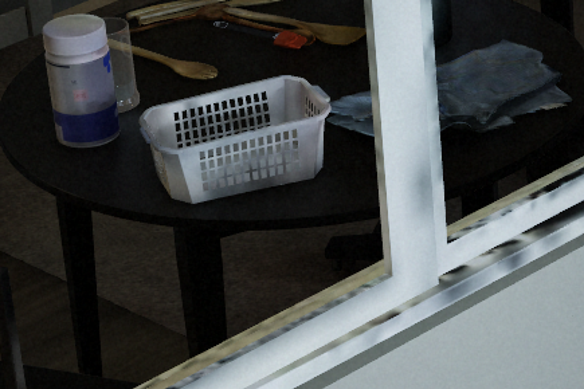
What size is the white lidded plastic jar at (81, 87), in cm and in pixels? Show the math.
Actual size ≈ 22.8 cm
Opposite edges: (71, 14), (90, 147)
Size in pixels = √((90 - 71)² + (147 - 14)²) = 134 px
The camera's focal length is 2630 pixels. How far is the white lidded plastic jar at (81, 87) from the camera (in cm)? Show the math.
Distance = focal length × actual size / size in pixels = 2630 × 22.8 / 134 = 447.5 cm
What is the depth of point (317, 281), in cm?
563.8
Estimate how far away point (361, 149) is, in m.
4.429
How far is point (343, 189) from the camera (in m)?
4.298
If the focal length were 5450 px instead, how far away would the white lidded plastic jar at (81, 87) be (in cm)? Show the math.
Distance = focal length × actual size / size in pixels = 5450 × 22.8 / 134 = 927.3 cm
